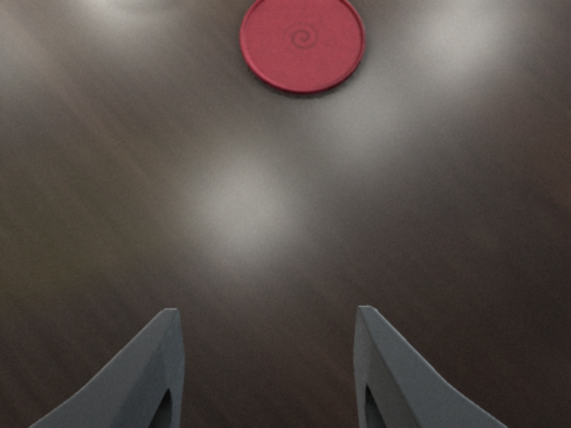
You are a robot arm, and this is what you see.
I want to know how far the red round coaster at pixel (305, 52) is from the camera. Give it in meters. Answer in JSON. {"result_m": 0.404}
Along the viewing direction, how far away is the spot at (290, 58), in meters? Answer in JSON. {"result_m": 0.402}
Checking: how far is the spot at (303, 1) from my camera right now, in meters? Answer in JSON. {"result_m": 0.417}
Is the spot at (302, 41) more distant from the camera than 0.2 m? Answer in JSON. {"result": true}
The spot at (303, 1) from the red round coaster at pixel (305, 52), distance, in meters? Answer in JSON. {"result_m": 0.042}
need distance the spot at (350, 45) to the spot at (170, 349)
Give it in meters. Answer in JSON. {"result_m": 0.342}
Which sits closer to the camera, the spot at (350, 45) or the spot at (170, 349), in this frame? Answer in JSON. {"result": "spot at (170, 349)"}
